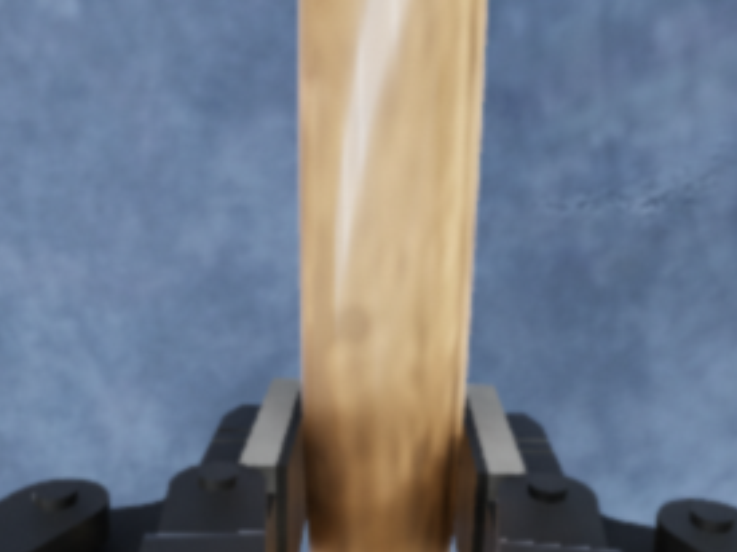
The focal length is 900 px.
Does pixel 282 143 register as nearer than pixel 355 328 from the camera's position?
No

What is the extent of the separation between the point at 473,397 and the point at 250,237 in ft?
0.26

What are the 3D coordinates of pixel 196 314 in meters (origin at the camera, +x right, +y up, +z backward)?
(-0.040, -0.009, -0.207)

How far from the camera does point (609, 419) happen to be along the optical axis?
213 millimetres

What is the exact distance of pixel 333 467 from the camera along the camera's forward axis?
13.1cm

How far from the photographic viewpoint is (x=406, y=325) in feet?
0.41

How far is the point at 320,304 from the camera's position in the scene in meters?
0.13

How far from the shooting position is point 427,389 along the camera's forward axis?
0.13 m

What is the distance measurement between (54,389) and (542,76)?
0.435ft

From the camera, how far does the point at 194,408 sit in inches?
8.36

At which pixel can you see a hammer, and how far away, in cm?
(365, 459), 12.9 cm

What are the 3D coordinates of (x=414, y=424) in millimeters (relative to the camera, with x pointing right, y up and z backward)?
(6, -21, -127)

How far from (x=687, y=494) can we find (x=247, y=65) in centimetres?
14.5

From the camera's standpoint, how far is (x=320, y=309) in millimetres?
126

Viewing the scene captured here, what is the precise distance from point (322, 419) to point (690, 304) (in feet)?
0.37

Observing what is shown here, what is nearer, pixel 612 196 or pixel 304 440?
pixel 304 440

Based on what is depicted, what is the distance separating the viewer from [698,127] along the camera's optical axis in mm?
198
